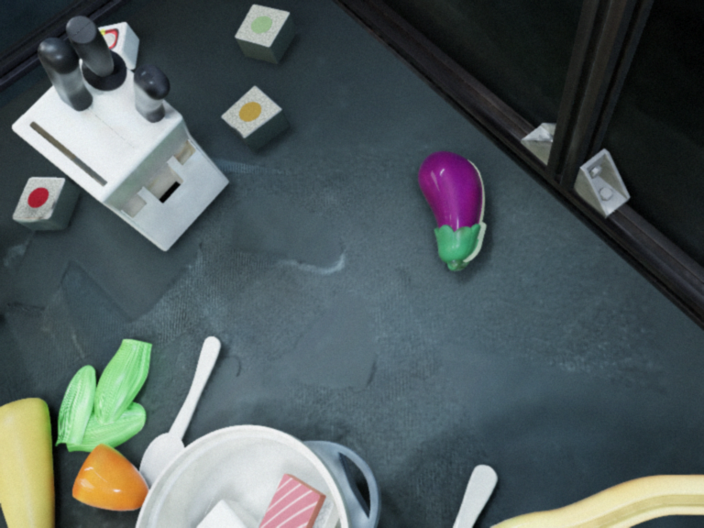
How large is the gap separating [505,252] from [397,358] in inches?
3.95

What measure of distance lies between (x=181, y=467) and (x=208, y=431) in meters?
0.06

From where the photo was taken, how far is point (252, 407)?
0.35m

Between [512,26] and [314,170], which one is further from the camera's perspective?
[314,170]

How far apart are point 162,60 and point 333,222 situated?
0.24m

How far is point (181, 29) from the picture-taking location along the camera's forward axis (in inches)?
19.80

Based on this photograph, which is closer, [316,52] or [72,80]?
[72,80]

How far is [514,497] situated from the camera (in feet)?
1.00

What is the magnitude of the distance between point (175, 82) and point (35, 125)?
18.9cm

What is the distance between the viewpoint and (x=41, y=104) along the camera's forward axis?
0.31 meters

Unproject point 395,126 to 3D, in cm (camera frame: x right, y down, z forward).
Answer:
(3.3, -10.5, 41.3)

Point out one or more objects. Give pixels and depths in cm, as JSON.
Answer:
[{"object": "knife block", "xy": [159, 196], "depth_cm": 42.4}, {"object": "sushi slice", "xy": [60, 203], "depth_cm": 43.2}, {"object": "black-handled utensil", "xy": [101, 60], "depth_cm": 28.4}, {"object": "green toy leaf", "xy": [135, 420], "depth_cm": 36.4}, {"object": "toy eggplant", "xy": [441, 179], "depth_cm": 34.8}]

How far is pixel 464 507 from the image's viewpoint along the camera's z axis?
0.988ft

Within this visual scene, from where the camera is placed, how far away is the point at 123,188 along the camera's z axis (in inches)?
12.87

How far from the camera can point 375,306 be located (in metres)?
0.36

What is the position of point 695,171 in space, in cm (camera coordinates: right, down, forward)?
(17.5, -4.7, 27.6)

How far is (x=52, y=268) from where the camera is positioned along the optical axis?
43.1cm

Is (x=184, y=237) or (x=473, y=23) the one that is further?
(x=184, y=237)
